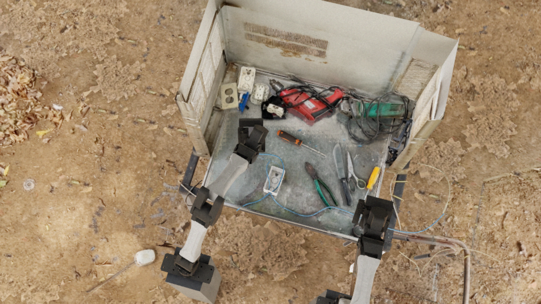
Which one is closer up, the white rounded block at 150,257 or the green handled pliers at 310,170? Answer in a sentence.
Between the white rounded block at 150,257 and the green handled pliers at 310,170, the lens is nearest to the green handled pliers.
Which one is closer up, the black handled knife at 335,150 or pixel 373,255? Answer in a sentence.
Between the black handled knife at 335,150 and pixel 373,255, the lens is nearest to pixel 373,255.
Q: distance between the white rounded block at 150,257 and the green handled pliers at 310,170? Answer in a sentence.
In the real scene, the white rounded block at 150,257 and the green handled pliers at 310,170 are separated by 115 centimetres, point to point.
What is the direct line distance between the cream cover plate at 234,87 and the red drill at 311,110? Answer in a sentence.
Measured point to point, the cream cover plate at 234,87 and the red drill at 311,110 are 34 centimetres apart.
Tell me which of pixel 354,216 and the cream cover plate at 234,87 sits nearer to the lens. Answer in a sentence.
Comparing how far pixel 354,216 and the cream cover plate at 234,87 are from the camera, the nearer is pixel 354,216.
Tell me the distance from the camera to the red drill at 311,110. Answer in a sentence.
The distance between the lens and the red drill at 311,110 is 243 centimetres.
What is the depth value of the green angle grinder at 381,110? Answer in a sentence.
The z-distance from the camera to the green angle grinder at 381,110 is 240 centimetres.
